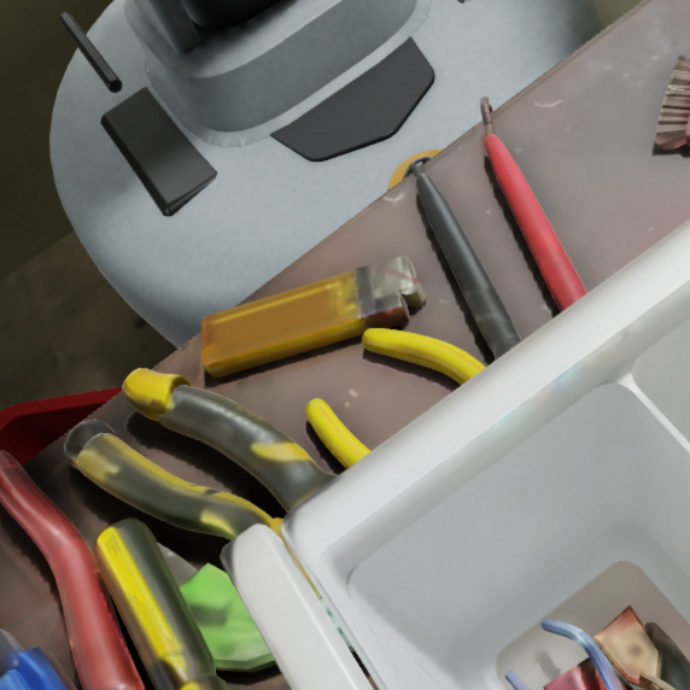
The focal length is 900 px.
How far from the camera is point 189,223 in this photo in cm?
79.6

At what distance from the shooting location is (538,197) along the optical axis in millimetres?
344

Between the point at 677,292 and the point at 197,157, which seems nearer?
the point at 677,292

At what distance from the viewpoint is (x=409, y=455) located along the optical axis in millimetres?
192

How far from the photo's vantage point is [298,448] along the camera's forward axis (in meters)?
0.301

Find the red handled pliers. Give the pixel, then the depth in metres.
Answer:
(60, 547), 0.311 metres

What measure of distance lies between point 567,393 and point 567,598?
0.299 feet

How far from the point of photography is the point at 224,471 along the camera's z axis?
32.8 centimetres

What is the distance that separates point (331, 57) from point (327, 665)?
0.697 m

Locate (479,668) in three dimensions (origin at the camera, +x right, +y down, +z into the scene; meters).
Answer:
(0.039, 0.093, 0.257)

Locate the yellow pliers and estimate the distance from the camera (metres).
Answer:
[396,345], 0.320 metres

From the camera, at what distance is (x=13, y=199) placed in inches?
52.27

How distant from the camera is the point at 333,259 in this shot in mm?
363

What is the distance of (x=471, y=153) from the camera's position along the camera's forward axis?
36.7cm

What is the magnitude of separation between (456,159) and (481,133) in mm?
16

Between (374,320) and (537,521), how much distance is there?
0.118 m

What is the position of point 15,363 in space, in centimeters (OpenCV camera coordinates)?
(-41.0, 2.3, 115.2)

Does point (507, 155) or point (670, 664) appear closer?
point (670, 664)

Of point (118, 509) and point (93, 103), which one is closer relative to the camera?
point (118, 509)
